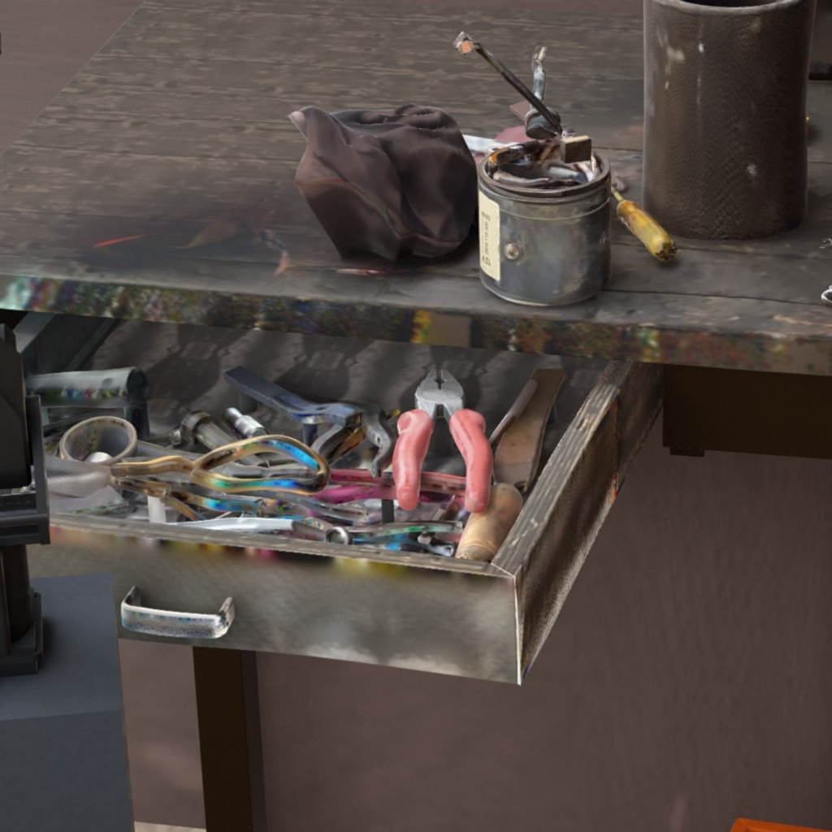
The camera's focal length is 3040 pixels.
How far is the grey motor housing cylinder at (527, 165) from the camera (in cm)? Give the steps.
Physical span ≈ 8.2 cm
Edge pixels: (478, 171), (605, 156)
Apparent span = √((605 − 478)² + (171 − 156)²) = 128 px
Depth = focal length × physical span / apparent span = 3040 × 8.2 / 128 = 194.7 cm
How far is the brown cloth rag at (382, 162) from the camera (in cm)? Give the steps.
Physical span ≈ 10.2 cm
Edge pixels: (381, 109), (386, 258)
Apparent span = √((386 − 381)² + (258 − 109)²) = 149 px
Depth = focal length × physical span / apparent span = 3040 × 10.2 / 149 = 208.1 cm
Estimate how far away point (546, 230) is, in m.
1.885
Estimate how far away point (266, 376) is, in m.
2.070
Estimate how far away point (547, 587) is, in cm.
176.7
